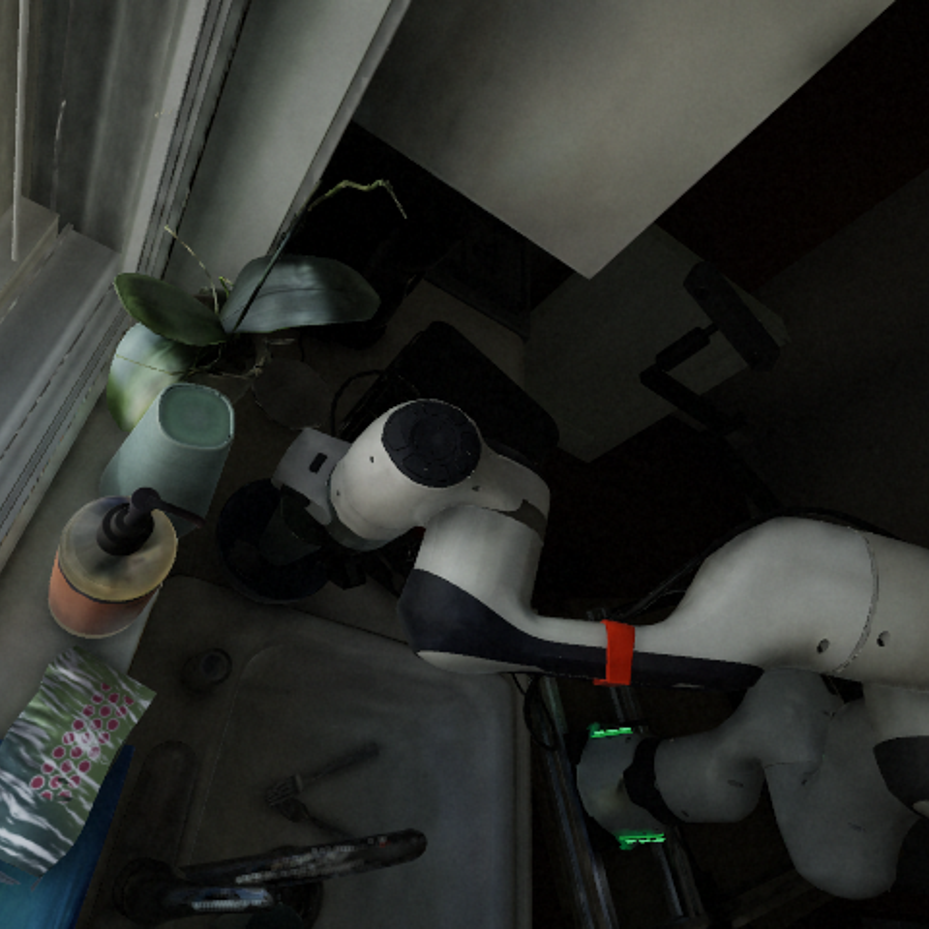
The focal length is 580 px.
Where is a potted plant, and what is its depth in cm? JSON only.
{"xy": [219, 347], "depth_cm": 47.2}
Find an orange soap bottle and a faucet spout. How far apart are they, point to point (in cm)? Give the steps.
Orange soap bottle: pixel (120, 585), depth ≈ 33.6 cm
Faucet spout: pixel (293, 864), depth ≈ 54.1 cm
Difference across the image ≈ 30.9 cm
Depth difference = 54.1 - 33.6 = 20.5 cm
Straight-line distance = √(difference across the image² + depth difference²) = √(30.9² + 20.5²) = 37.1 cm
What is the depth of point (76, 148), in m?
0.449
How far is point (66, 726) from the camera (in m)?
0.368
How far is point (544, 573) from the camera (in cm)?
224.3
